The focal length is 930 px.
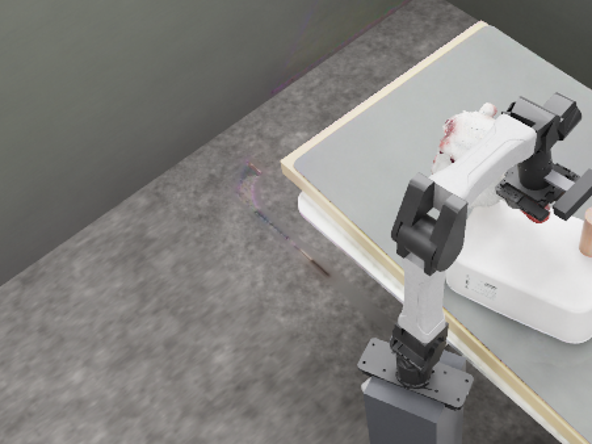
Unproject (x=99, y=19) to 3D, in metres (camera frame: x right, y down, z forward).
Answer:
(-0.542, -0.559, 2.537)

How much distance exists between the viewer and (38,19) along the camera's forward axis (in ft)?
7.89

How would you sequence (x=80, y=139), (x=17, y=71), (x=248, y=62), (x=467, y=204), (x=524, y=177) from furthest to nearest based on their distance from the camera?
(x=248, y=62) → (x=80, y=139) → (x=17, y=71) → (x=524, y=177) → (x=467, y=204)

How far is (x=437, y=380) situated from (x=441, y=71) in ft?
2.58

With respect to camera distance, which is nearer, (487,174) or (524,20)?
(487,174)

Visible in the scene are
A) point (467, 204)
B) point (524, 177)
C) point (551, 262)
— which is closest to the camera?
point (467, 204)

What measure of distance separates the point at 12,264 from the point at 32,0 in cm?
89.2

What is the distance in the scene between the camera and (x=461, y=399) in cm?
164.2

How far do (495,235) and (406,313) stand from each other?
0.992 feet

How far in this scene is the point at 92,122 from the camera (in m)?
2.75

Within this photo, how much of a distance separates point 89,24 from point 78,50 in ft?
0.27

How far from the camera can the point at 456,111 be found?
2064 mm

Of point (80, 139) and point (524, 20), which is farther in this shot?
point (524, 20)

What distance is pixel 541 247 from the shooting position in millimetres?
1717

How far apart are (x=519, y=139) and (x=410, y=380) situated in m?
0.49

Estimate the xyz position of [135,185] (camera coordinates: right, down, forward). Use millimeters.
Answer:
(-527, -119, 3036)

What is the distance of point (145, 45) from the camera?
270.5 centimetres

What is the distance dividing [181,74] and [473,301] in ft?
4.71

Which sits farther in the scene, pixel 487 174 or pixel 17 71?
pixel 17 71

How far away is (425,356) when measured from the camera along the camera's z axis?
158.4 cm

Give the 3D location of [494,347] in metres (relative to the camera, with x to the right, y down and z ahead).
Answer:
(0.359, 0.228, 1.709)

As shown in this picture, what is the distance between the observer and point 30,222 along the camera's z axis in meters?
2.81

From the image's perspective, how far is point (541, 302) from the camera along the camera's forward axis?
166.3cm
